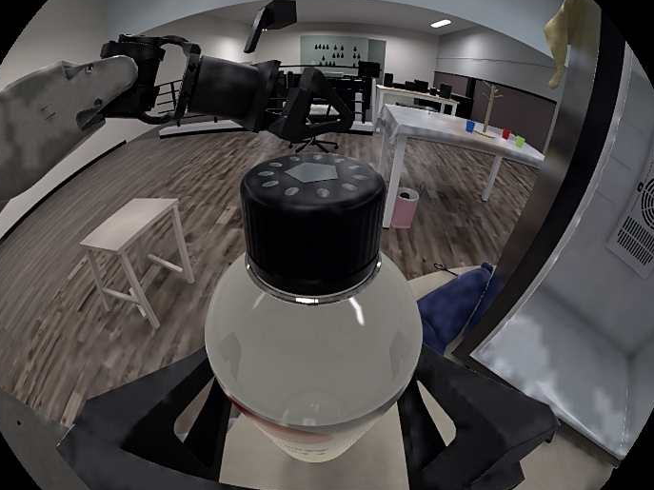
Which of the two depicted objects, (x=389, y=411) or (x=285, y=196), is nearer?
(x=285, y=196)

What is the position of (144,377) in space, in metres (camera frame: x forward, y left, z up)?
(0.053, 0.052, -0.038)

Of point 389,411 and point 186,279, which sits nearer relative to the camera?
point 389,411

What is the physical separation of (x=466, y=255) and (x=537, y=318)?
144.0 centimetres

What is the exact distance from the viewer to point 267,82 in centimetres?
17.2

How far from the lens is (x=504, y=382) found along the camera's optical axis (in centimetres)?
23.8

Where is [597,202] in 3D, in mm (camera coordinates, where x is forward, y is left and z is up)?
(220, -401, 65)

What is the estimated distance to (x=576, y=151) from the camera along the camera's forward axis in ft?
0.366

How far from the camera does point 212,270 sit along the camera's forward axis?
1402mm

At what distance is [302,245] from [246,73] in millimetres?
215

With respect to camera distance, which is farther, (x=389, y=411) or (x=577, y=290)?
(x=577, y=290)

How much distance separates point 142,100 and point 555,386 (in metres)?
0.563

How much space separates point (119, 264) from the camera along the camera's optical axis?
1376 mm

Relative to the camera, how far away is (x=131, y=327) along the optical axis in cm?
103.8

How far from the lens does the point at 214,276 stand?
1369mm

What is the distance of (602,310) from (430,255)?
1.341 metres

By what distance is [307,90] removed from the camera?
0.178 m

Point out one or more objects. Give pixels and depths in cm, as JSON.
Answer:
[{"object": "clear plastic drink bottle", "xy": [287, 346], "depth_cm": 5.0}, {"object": "yellow cloth", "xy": [554, 84], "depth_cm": 18.3}]
